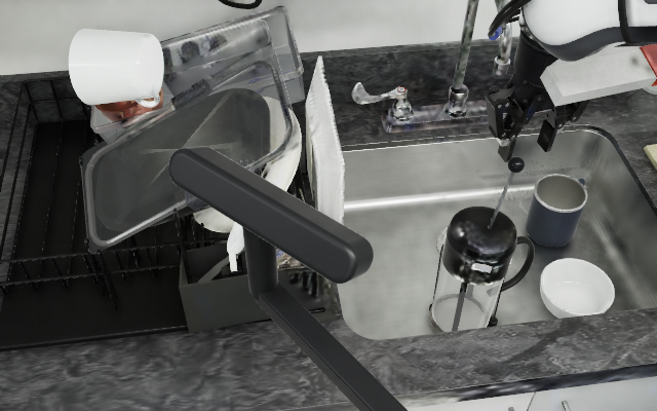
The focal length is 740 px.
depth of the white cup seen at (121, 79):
105.8 centimeters
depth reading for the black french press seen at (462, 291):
108.8 centimeters
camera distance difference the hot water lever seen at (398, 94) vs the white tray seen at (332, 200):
24.0 centimeters
